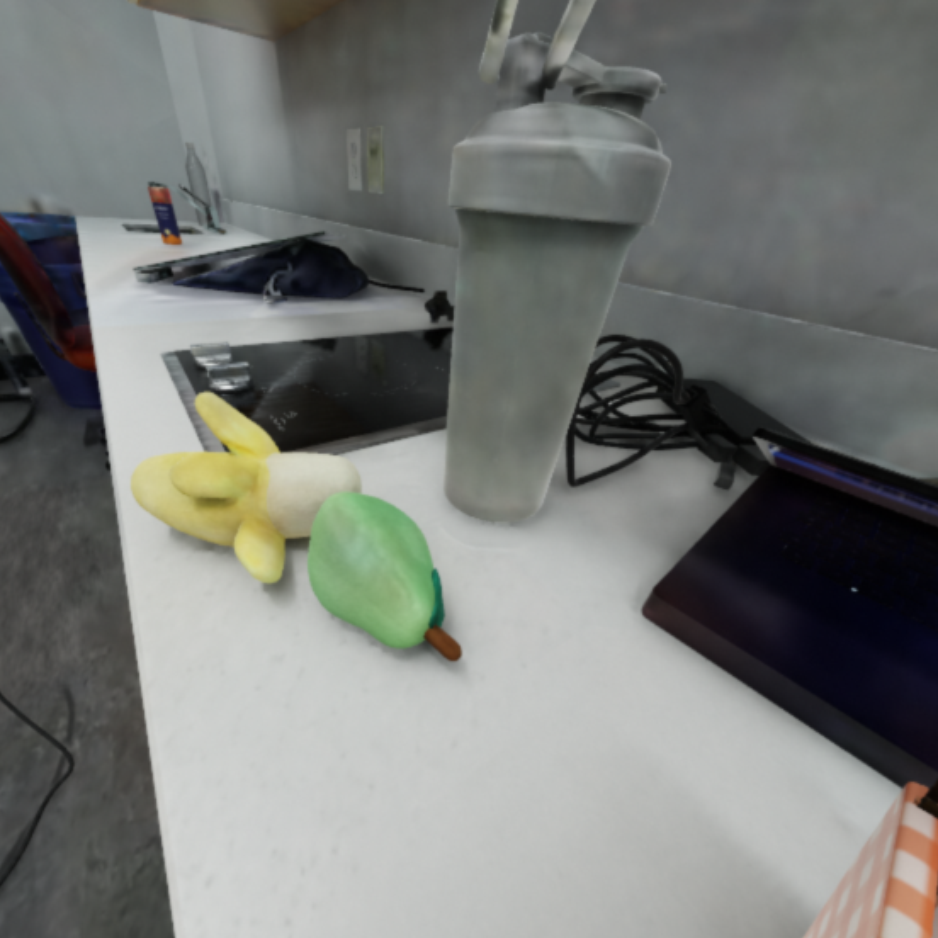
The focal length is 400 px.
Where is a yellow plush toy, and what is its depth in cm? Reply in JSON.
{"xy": [211, 490], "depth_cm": 19.8}
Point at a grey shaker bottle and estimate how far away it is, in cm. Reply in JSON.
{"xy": [498, 440], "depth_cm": 23.7}
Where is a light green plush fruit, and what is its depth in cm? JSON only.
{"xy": [383, 544], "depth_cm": 18.2}
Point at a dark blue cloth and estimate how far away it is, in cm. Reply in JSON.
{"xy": [305, 271], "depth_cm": 75.7}
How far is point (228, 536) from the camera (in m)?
0.224
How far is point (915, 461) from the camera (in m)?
0.380
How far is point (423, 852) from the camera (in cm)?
13.6
